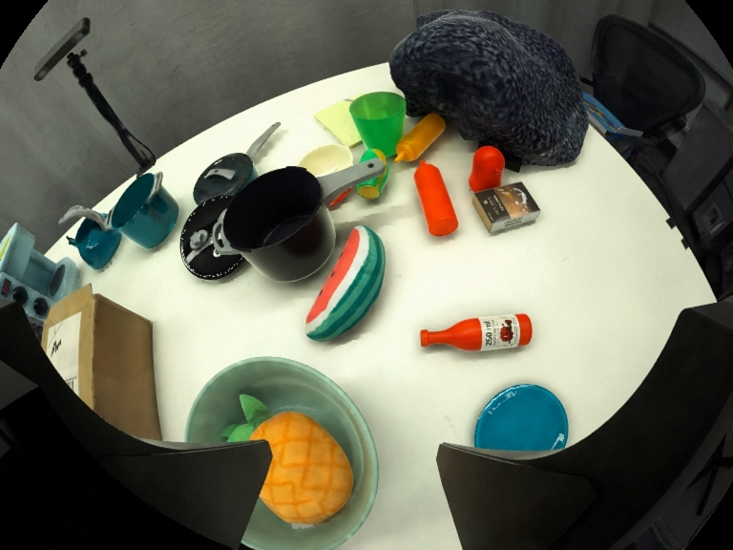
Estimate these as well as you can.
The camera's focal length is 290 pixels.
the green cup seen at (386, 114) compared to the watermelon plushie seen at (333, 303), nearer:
The watermelon plushie
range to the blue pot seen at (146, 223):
36.0 cm
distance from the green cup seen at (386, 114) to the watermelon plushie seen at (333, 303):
29.9 cm
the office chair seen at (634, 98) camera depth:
63.4 cm
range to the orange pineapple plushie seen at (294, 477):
16.4 cm
